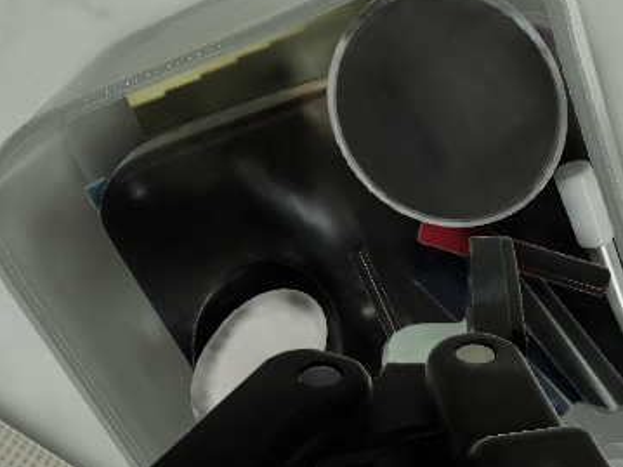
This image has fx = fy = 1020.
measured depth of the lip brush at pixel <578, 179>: 242 millimeters
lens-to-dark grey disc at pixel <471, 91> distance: 230 millimeters
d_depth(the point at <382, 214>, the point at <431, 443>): 146 millimeters
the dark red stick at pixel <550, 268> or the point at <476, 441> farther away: The dark red stick at pixel <550, 268>
